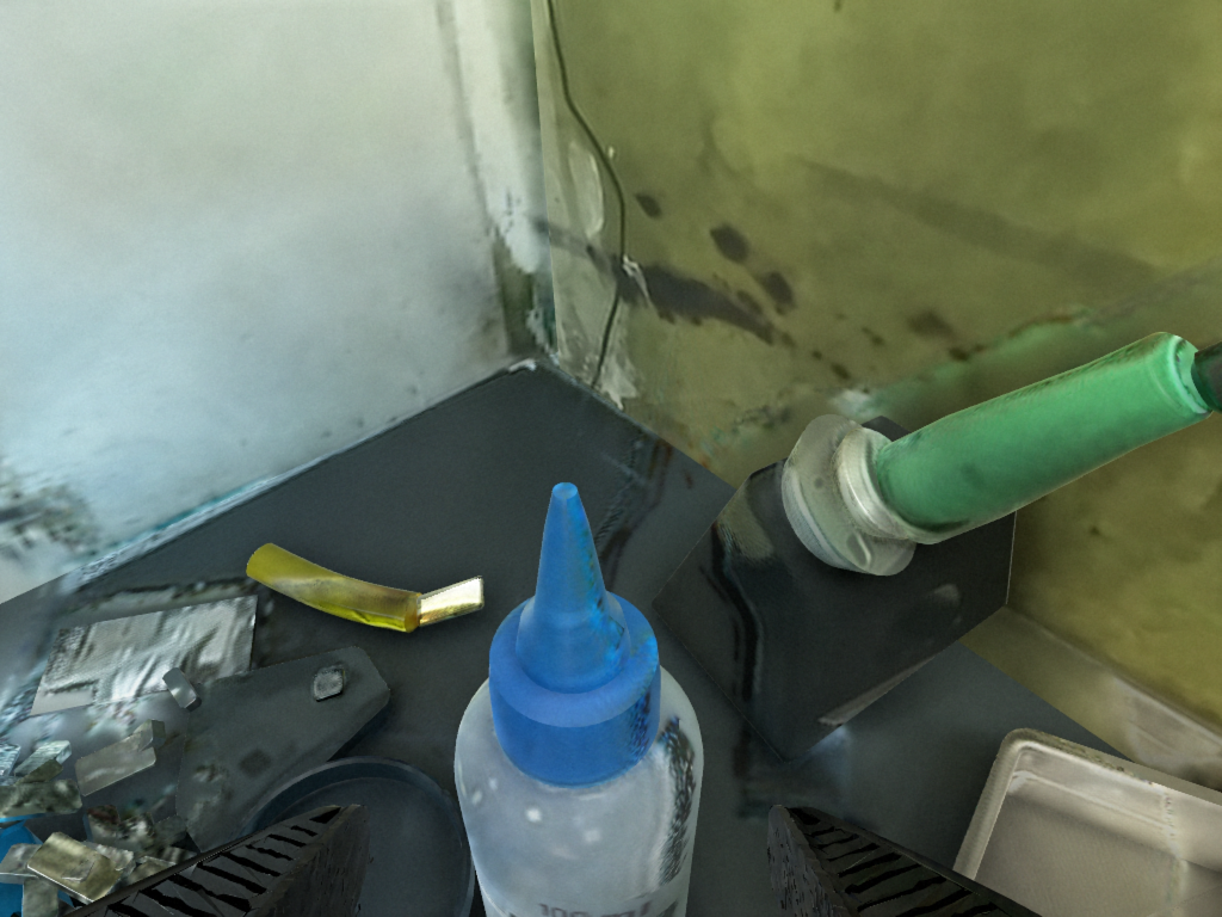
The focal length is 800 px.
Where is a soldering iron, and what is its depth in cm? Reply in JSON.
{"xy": [1135, 386], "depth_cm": 10.6}
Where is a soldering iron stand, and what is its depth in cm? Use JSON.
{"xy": [761, 619], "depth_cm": 16.8}
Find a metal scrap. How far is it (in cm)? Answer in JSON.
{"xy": [48, 794], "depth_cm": 15.7}
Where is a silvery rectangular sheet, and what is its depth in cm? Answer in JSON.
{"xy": [100, 656], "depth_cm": 19.9}
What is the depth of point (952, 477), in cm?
13.2
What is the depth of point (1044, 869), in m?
0.160
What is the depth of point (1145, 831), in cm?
16.2
